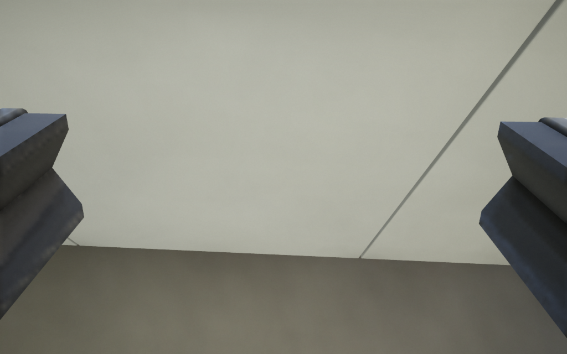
Quick one: depth of the surface at 21,112, in centimetres? Roughly is fine. Number only.
8
Would you say the surface at 56,209 sits under 10 cm away from the camera? Answer yes or no.
yes
What's the depth of the surface at 31,119 in this frame, in centimetres? Roughly is fine. Number only.
8
Let me know the depth of the surface at 30,264. Use centimetres. Roughly is fine. Number only.
7
What depth does the camera see the surface at 67,211 at, in centimetres? Roughly is fine. Number only.
9
What depth would a depth sensor at the camera report for the surface at 36,267, in centimetres? Roughly is fine. Number only.
8
For this image, determine the depth of the surface at 523,176. Use centimetres. Roughly is fine. Number only.
8
